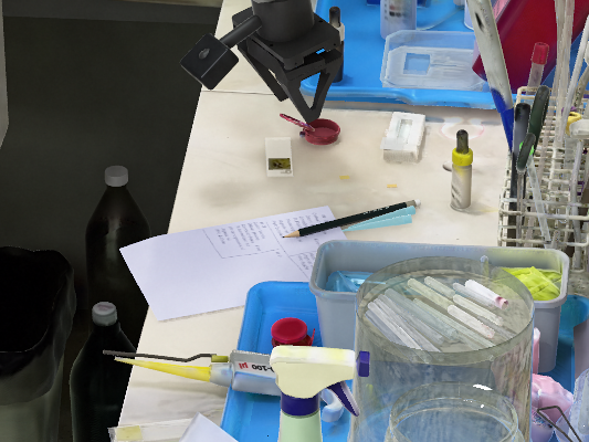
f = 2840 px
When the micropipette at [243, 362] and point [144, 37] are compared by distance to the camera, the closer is the micropipette at [243, 362].
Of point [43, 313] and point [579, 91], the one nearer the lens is point [579, 91].
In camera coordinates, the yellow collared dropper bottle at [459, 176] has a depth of 9.0 feet.
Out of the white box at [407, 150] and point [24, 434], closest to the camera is the white box at [407, 150].
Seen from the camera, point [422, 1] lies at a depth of 10.2 feet.
